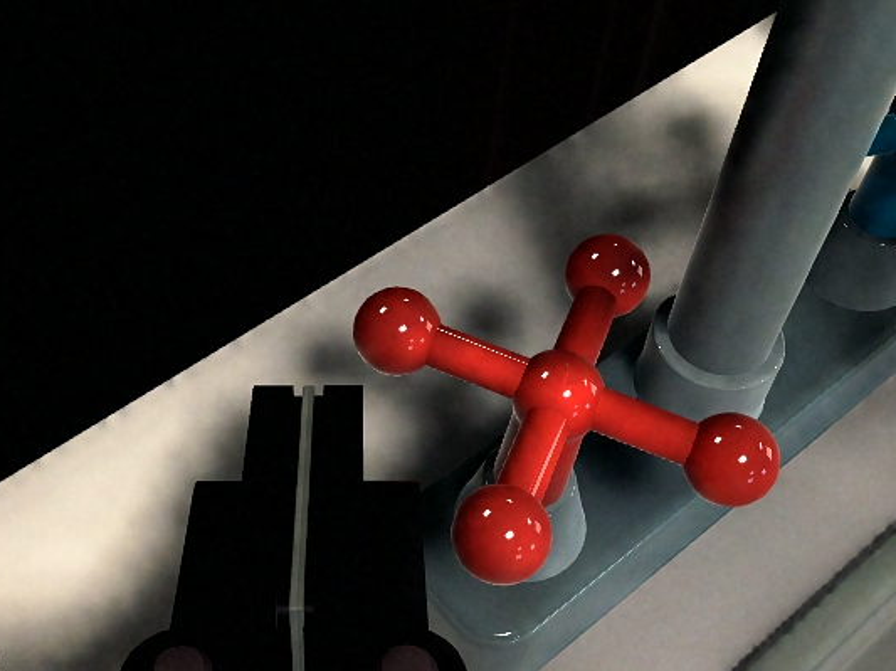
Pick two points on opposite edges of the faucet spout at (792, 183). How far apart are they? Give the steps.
True size ≈ 1.7 cm
Edge pixels: (724, 159), (843, 201)
Apparent size = √((843 - 724)² + (201 - 159)²) = 126 px
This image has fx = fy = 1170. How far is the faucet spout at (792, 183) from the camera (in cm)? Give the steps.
Distance = focal length · true size / apparent size = 1170 · 1.7 / 126 = 15.8 cm
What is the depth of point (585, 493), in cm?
19.6
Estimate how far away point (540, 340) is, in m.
0.242
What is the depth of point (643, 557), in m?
0.196
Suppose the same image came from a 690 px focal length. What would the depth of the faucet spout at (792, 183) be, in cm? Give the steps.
Distance = focal length · true size / apparent size = 690 · 1.7 / 126 = 9.3 cm
